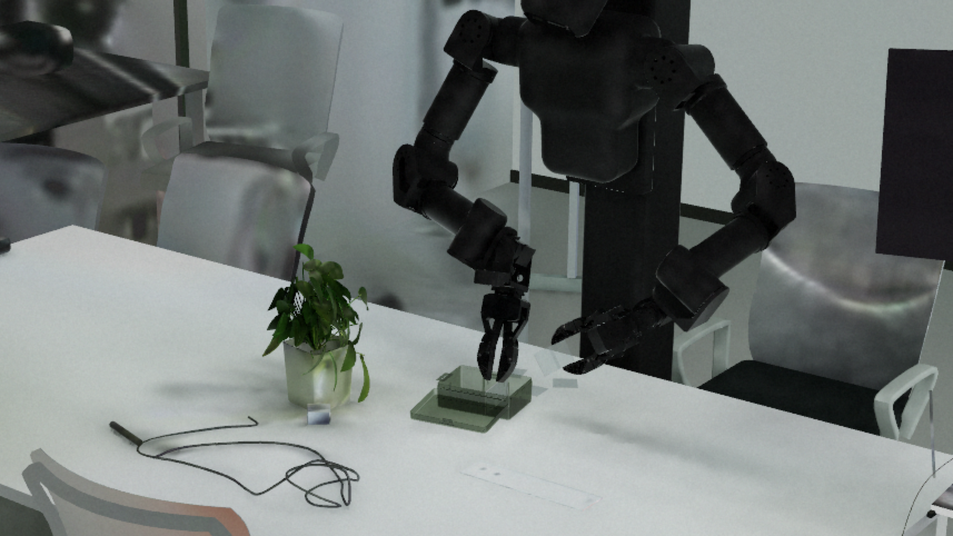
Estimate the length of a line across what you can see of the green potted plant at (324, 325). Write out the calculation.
Physical size ≈ 18.7 cm
Edge pixels: (268, 327), (362, 325)
Apparent size = √((362 - 268)² + (327 - 325)²) = 94 px
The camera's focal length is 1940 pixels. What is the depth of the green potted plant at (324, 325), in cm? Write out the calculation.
Depth = focal length · physical size / apparent size = 1940 · 18.7 / 94 = 385.9 cm
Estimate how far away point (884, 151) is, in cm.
304.1
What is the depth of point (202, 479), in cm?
351.0
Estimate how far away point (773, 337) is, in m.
4.83
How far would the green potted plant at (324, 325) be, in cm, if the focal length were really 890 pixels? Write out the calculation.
Depth = focal length · physical size / apparent size = 890 · 18.7 / 94 = 177.1 cm
